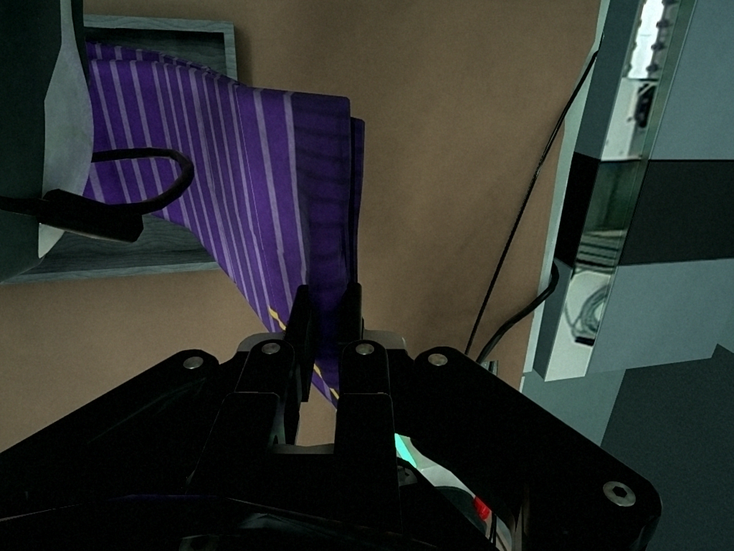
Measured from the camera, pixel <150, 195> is 414 millimeters away.
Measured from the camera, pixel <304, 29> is 434 millimeters away.
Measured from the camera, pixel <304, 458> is 97 millimeters away.
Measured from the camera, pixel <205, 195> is 335 millimeters away.
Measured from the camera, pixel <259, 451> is 90 millimeters away.
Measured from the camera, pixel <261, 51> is 433 millimeters away.
